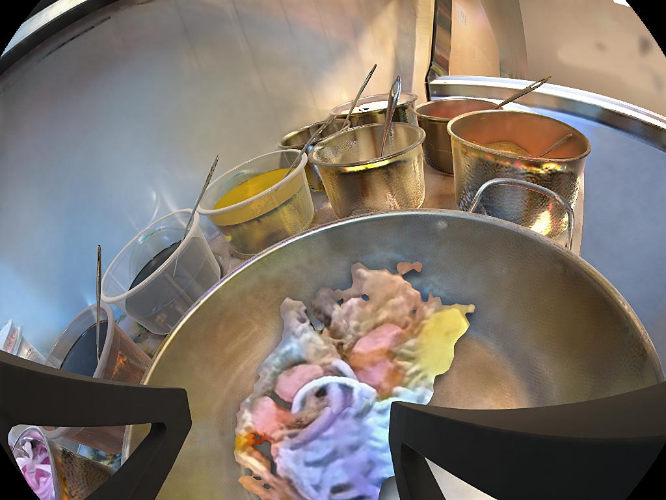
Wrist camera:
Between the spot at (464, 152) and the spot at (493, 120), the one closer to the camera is the spot at (464, 152).
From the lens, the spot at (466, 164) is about 9.8 inches away.
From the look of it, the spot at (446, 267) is 8.1 inches from the camera.
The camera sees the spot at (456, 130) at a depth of 11.7 inches.
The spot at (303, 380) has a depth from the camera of 7.6 inches.
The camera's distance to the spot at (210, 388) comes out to 7.1 inches.
